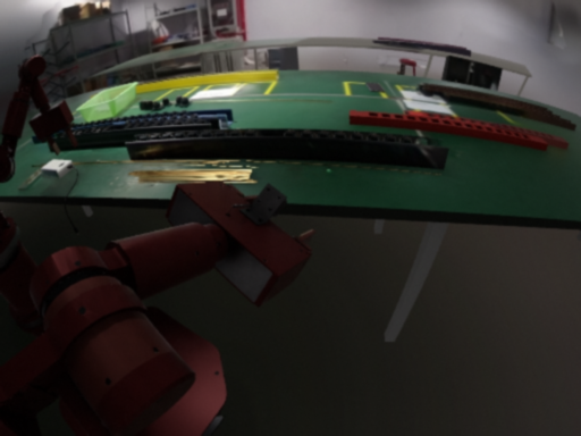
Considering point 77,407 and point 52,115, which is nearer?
point 77,407

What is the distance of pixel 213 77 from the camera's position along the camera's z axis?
146.4 centimetres

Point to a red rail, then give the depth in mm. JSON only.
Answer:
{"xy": [367, 119], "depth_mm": 888}

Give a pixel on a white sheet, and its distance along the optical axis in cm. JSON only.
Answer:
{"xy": [407, 102], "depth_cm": 111.1}

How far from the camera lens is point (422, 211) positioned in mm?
558

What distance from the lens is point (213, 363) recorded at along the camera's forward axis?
80.1 centimetres

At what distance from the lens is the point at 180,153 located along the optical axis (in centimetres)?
76.0

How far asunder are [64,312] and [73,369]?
2.9cm

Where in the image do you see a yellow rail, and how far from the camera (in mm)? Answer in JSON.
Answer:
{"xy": [205, 80], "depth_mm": 1476}

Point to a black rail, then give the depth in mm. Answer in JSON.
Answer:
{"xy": [410, 153], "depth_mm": 667}

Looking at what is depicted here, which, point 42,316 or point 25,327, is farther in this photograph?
point 25,327

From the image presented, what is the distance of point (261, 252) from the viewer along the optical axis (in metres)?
0.257

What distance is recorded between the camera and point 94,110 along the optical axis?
45.55 inches

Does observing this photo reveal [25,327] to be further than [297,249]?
Yes

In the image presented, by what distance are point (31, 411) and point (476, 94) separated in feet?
5.716

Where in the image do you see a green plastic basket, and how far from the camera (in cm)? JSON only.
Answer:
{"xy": [92, 111], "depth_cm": 116.0}

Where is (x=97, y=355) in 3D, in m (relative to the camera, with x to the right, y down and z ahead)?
(-0.089, 0.063, 0.103)

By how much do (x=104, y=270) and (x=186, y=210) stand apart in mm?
135

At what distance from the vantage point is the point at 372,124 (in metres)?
0.895

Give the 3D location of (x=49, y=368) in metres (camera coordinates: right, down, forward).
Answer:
(-0.118, 0.074, 0.095)

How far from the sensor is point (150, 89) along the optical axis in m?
1.535

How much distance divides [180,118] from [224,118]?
0.485 feet
